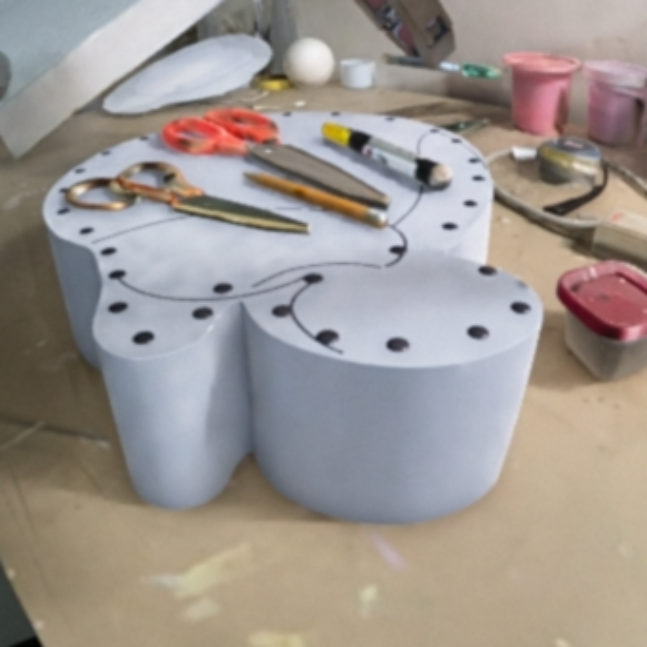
Query: What depth would a depth sensor at the camera report for the tape measure located at (x=583, y=170) (centimetres)?
Result: Roughly 59.0 cm
Query: Give the depth of the pink tub located at (x=539, y=113) relative to the camera. (in centimetres)
Result: Roughly 74.2 cm
Query: Give me the depth of the dull orange scissors located at (x=244, y=212). (in centimetres)
Result: Roughly 32.5 cm
